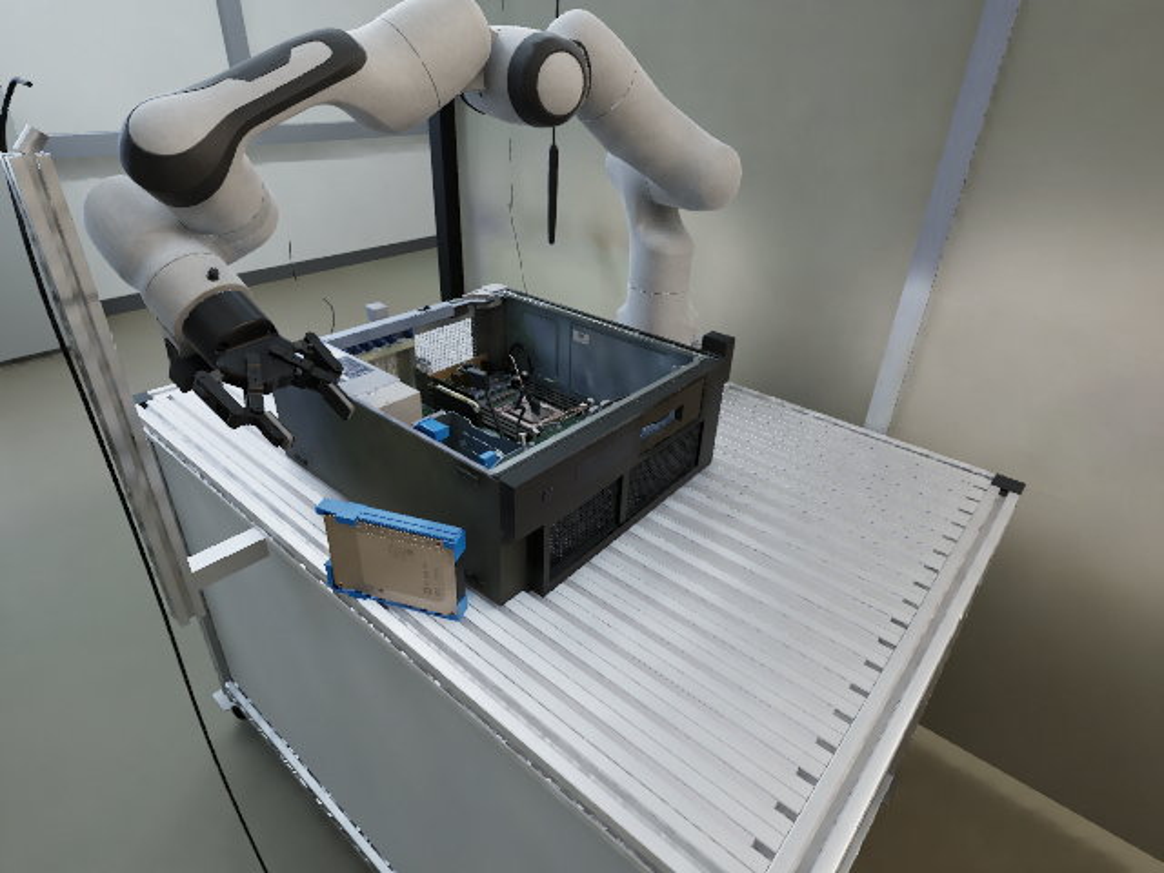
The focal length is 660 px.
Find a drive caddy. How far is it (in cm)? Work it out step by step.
Pixel: (379, 571)
Endpoints: (327, 543), (463, 575)
Size in the image = √((463 − 327)² + (575 − 543)²) = 140 px
Real size ≈ 15.1 cm
Distance = focal length × real size / size in the image = 660 × 15.1 / 140 = 71.2 cm
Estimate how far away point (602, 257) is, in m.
1.607
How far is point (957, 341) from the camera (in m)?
1.159
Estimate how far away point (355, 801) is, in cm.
111.0
